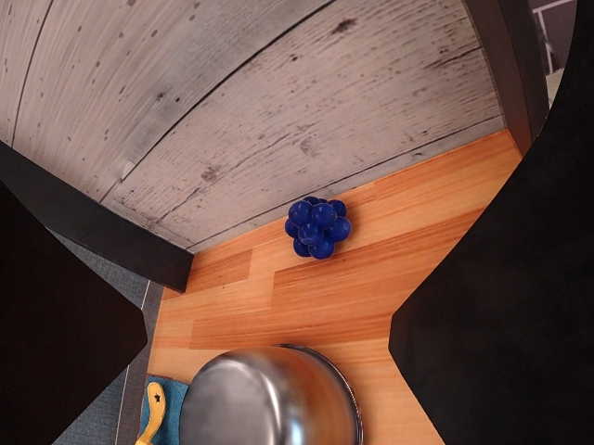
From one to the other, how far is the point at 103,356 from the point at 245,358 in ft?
0.321

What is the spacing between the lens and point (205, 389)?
0.151 meters

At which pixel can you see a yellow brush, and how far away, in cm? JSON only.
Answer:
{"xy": [160, 412], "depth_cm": 22.7}

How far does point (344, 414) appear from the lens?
0.434 ft

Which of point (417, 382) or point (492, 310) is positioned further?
point (417, 382)

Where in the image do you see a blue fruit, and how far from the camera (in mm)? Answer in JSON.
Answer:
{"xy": [322, 218], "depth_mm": 190}

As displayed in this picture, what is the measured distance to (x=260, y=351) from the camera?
15.5 cm

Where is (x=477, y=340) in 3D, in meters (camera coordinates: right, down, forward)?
(0.029, 0.019, 0.041)

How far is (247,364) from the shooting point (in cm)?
14.3

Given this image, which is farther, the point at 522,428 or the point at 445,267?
the point at 445,267

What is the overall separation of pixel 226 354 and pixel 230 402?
0.098ft

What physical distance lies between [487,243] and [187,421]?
0.183 m

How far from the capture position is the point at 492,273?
0.128 ft

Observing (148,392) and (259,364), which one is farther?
(148,392)

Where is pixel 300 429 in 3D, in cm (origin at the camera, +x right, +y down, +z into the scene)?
(0.1, 9.1, 11.4)

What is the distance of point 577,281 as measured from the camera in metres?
0.023

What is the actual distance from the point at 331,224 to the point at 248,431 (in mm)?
130

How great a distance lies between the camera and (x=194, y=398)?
153 mm

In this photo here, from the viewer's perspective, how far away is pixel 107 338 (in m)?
0.063
